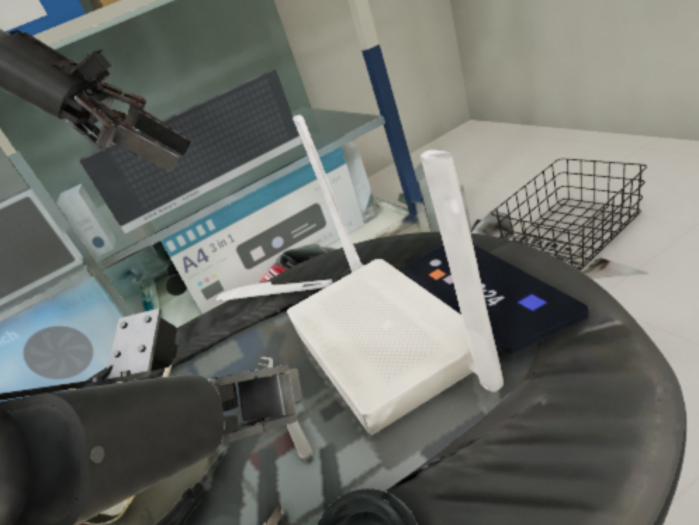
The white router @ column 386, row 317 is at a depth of three hundred seventy-one millimetres.
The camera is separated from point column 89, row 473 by one hundred thirty-one millimetres.
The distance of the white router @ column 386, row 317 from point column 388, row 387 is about seventy-three millimetres.
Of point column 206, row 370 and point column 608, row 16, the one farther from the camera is point column 608, row 16.
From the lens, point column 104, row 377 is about two hundred thirteen millimetres away.
